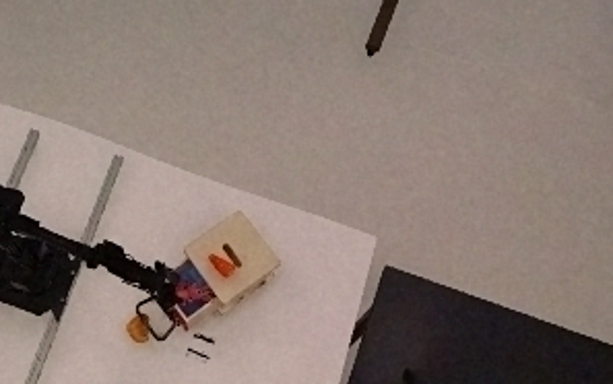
In this image, the depth of the wooden drawer box located at (x=250, y=259) is roughly 5.4 feet.
Seen from the camera, point (x=306, y=254) lies at a depth of 5.8 feet.
The camera sees point (x=302, y=230) at a depth of 5.9 feet.
